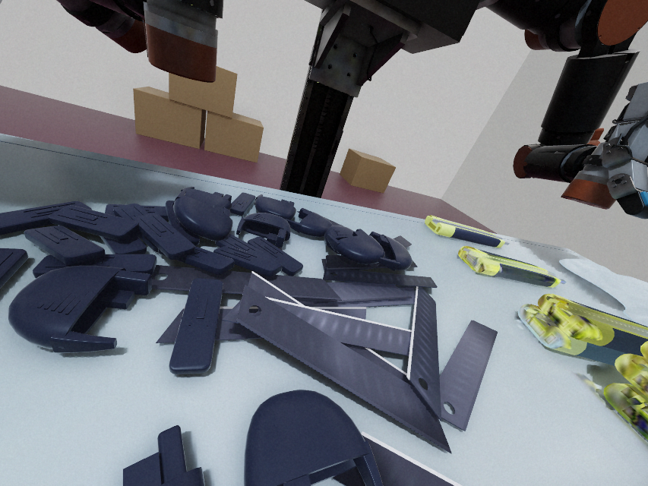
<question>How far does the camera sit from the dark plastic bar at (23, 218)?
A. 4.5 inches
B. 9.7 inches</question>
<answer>A</answer>
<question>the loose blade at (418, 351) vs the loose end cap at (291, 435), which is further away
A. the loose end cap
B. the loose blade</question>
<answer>B</answer>
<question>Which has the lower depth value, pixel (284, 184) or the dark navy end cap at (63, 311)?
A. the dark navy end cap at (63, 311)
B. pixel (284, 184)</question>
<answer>A</answer>
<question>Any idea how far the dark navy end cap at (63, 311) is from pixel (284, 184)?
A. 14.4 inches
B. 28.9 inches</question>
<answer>B</answer>
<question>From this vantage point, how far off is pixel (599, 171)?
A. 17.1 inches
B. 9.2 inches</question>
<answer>A</answer>
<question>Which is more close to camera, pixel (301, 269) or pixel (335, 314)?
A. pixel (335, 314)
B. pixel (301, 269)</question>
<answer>A</answer>
